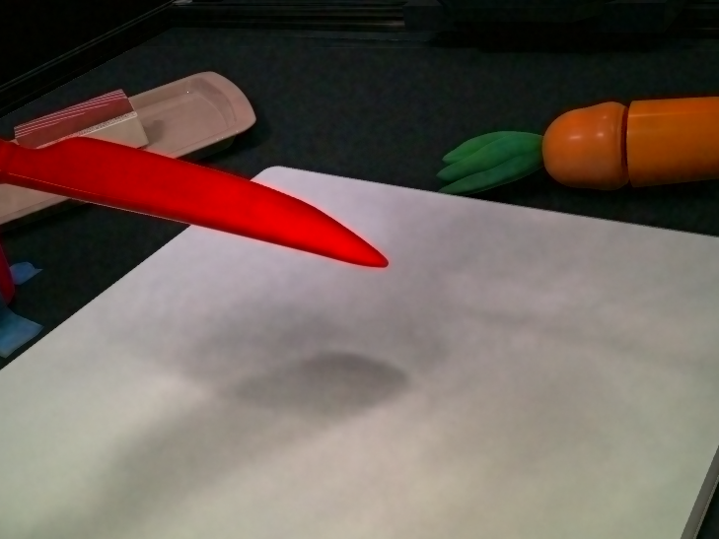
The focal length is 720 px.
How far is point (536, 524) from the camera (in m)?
0.207
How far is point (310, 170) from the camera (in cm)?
42.9
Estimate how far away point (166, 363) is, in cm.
30.2
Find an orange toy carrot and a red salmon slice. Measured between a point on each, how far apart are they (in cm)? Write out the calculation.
Orange toy carrot: at (586, 146), depth ≈ 32.3 cm
Red salmon slice: at (74, 123), depth ≈ 48.6 cm
Difference in the image plane ≈ 29.3 cm
Depth difference = 48.6 - 32.3 = 16.3 cm
Distance = √(difference in the image plane² + depth difference²) = √(29.3² + 16.3²) = 33.5 cm
